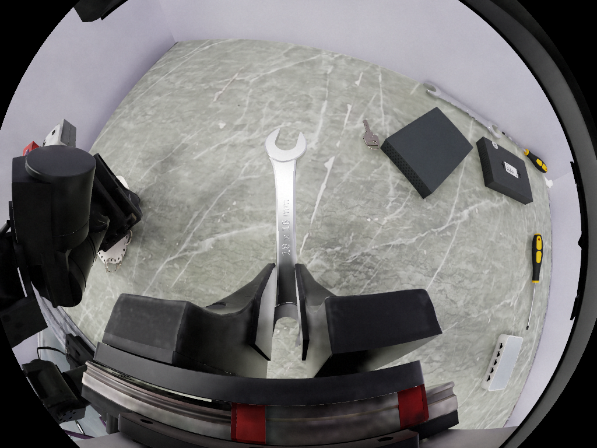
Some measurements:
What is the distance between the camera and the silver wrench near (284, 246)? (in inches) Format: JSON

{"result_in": 6.0}

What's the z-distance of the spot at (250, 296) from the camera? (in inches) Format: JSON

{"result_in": 3.4}

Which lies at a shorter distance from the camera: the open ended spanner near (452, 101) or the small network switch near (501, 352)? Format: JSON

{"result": "small network switch"}

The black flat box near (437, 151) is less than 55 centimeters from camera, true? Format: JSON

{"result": true}

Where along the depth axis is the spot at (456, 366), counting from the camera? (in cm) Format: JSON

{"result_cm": 21.6}

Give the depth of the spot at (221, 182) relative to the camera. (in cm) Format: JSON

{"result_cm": 27.6}

